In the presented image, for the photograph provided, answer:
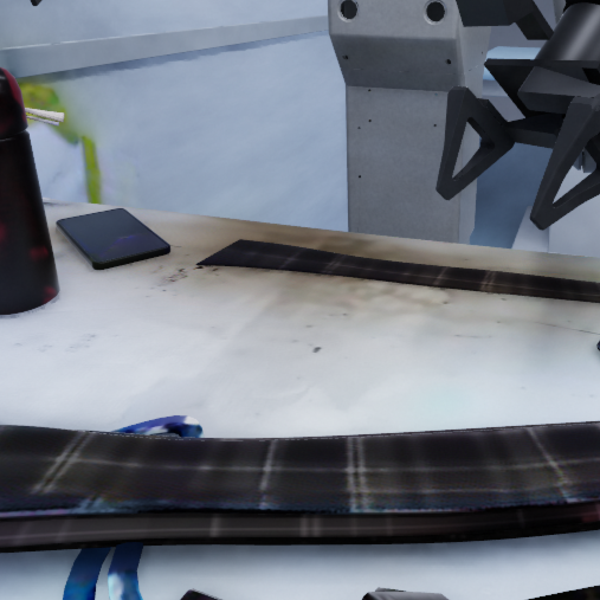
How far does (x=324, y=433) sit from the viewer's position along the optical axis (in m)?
0.425

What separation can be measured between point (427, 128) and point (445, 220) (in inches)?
5.70

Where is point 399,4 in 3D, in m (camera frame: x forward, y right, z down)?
(0.807, 0.129, -0.386)

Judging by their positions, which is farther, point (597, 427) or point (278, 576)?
point (597, 427)

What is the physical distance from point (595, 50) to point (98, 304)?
45.9 centimetres

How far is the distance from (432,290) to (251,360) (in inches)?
7.40

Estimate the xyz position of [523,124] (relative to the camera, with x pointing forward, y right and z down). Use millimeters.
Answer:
(451, 165, -129)

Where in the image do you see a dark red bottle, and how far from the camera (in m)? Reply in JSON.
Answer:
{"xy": [0, 194], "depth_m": 0.555}

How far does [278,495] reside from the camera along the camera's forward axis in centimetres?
34.4

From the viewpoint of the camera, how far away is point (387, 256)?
2.212ft

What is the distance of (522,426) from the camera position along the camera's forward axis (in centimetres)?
39.3

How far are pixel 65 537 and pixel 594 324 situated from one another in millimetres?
409

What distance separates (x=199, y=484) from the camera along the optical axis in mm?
355

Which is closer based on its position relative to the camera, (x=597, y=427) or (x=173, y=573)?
(x=173, y=573)

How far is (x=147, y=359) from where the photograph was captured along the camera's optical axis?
1.715 ft

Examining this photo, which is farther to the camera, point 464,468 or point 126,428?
point 126,428

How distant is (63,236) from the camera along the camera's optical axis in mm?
774

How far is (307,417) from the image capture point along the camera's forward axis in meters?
0.442

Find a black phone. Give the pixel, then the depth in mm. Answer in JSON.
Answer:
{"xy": [115, 243], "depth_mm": 722}

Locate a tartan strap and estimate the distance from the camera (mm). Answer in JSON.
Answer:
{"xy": [309, 526], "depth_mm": 326}
